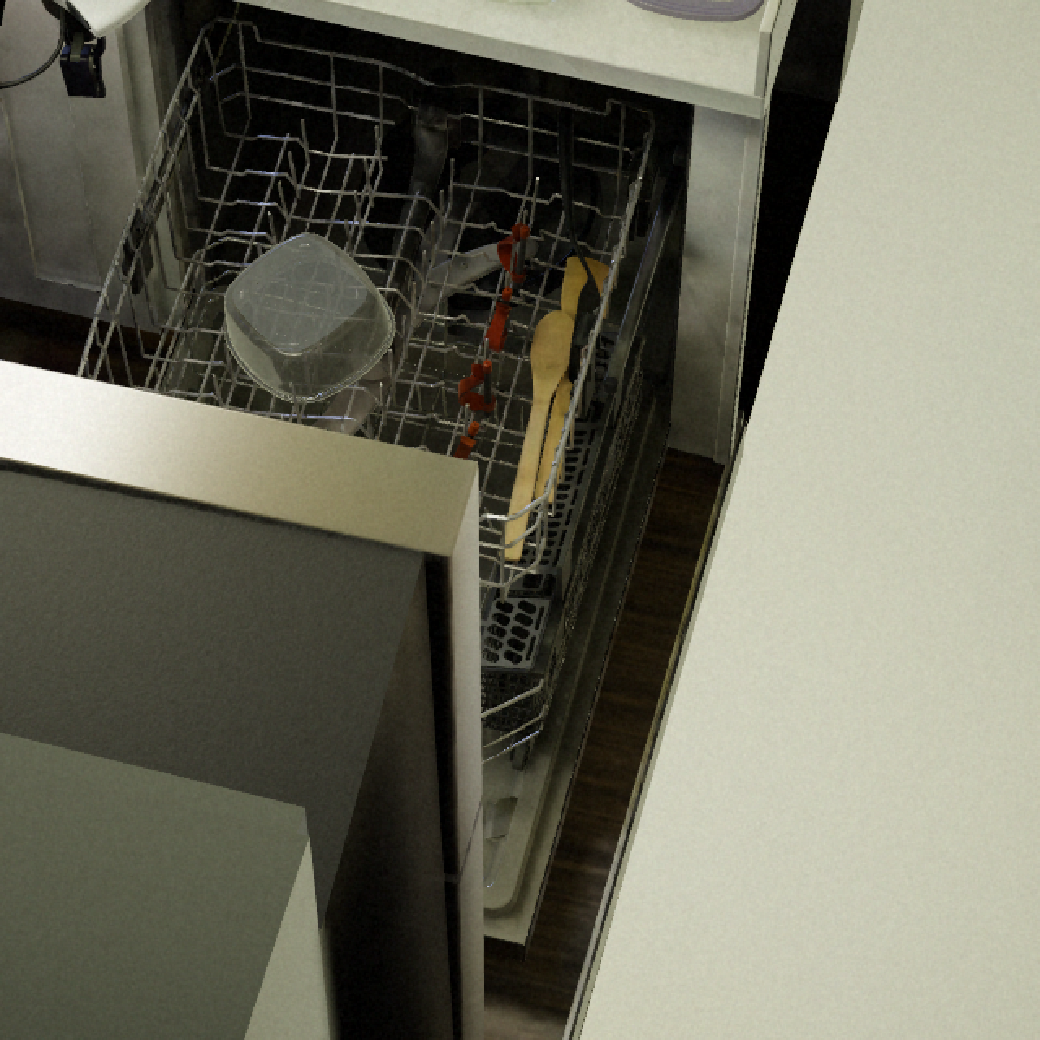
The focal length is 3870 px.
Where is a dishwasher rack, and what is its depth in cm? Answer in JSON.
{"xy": [520, 754], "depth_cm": 431.2}
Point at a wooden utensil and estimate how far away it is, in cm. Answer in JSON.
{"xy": [551, 348], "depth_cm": 419.2}
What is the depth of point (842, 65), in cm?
493.8
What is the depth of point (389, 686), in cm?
271.7
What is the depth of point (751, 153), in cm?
405.0
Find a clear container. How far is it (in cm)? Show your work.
Pixel: (309, 280)
Opposite edges: (255, 261), (354, 381)
Size in pixels = sqrt((354 - 255)^2 + (381 - 261)^2) = 156 px
Physical size ≈ 16.8 cm
Distance from the camera = focal length * physical size / size in pixels = 3870 * 16.8 / 156 = 416.8 cm
